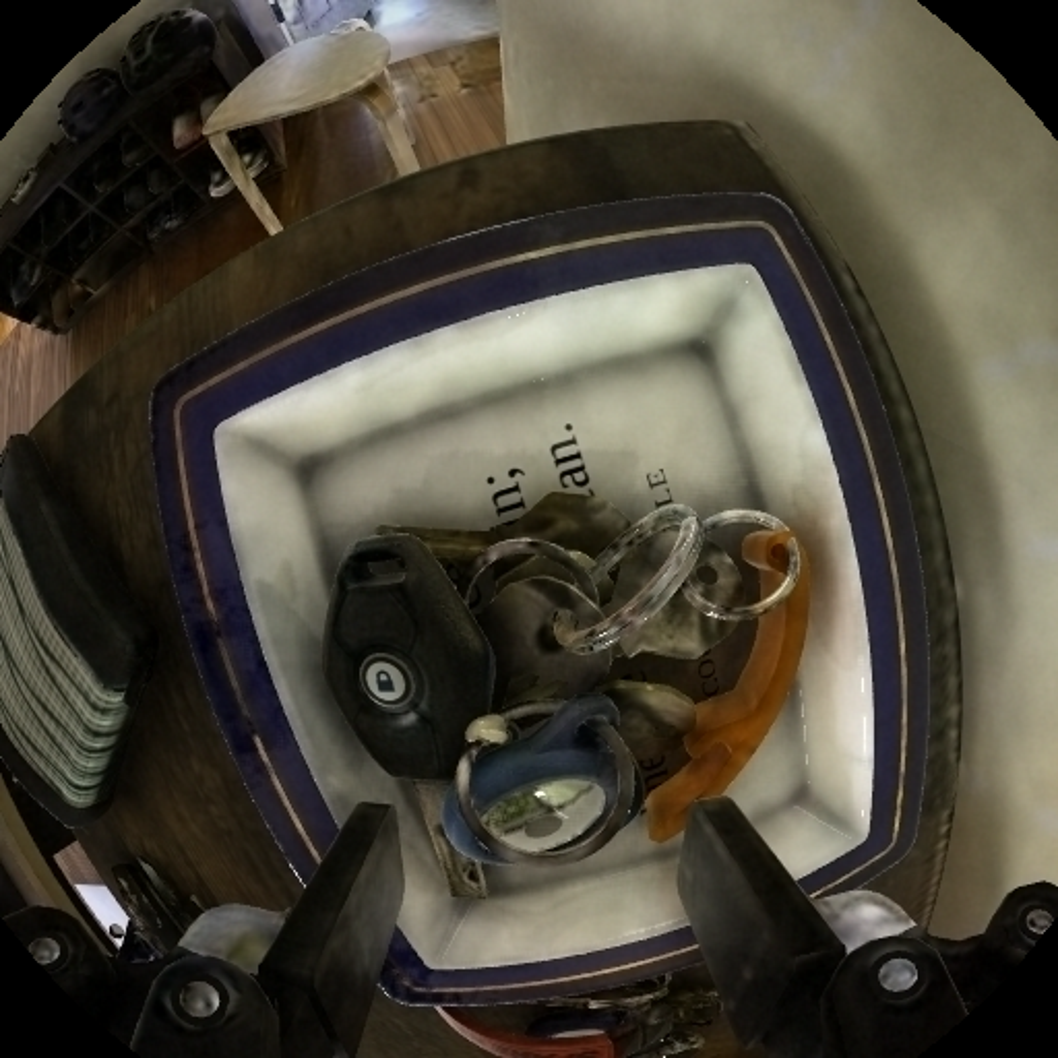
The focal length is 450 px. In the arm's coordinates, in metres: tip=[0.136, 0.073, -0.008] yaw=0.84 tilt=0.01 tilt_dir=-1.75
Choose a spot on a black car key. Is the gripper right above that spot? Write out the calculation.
Black car key: at (432, 672)
Going straight down, the gripper lands at: (546, 815)
Gap right in the image ~ -0.020 m
Gap up in the image ~ 0.029 m
Image right, in the arm's axes = (cos(yaw), sin(yaw)) = (cos(0.84), sin(0.84)) = (0.667, 0.745)
Image up, in the arm's axes = (-sin(yaw), cos(yaw)) = (-0.745, 0.667)
Move = gap right * image right + gap up * image up = -0.020 * (0.667, 0.745) + 0.029 * (-0.745, 0.667) = (-0.035, 0.004) m
Target = tip + move = (0.136, 0.073) + (-0.035, 0.004) = (0.101, 0.077) m
Length of the move = sqrt((-0.035)**2 + 0.004**2) = 0.035 m
Lined up (within 0.02 m)? 0.035 >= 0.02, so no
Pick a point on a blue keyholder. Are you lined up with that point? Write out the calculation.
Blue keyholder: at (577, 806)
Going straight down, the gripper lands at: (546, 815)
Gap right in the image ~ 0.006 m
Gap up in the image ~ 0.001 m
Image right, in the arm's axes = (cos(yaw), sin(yaw)) = (cos(0.84), sin(0.84)) = (0.667, 0.745)
Image up, in the arm's axes = (-sin(yaw), cos(yaw)) = (-0.745, 0.667)
Move = gap right * image right + gap up * image up = 0.006 * (0.667, 0.745) + 0.001 * (-0.745, 0.667) = (0.003, 0.005) m
Target = tip + move = (0.136, 0.073) + (0.003, 0.005) = (0.139, 0.078) m
Length of the move = sqrt(0.003**2 + 0.005**2) = 0.006 m
Lined up (within 0.02 m)? 0.006 < 0.02, so yes
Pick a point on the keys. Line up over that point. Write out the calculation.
Keys: at (577, 612)
Going straight down, the gripper lands at: (546, 815)
Gap right in the image ~ 0.004 m
Gap up in the image ~ 0.039 m
Image right, in the arm's axes = (cos(yaw), sin(yaw)) = (cos(0.84), sin(0.84)) = (0.667, 0.745)
Image up, in the arm's axes = (-sin(yaw), cos(yaw)) = (-0.745, 0.667)
Move = gap right * image right + gap up * image up = 0.004 * (0.667, 0.745) + 0.039 * (-0.745, 0.667) = (-0.026, 0.029) m
Target = tip + move = (0.136, 0.073) + (-0.026, 0.029) = (0.110, 0.102) m
Length of the move = sqrt((-0.026)**2 + 0.029**2) = 0.039 m
Lined up to begin with (within 0.02 m)? 0.039 >= 0.02, so no
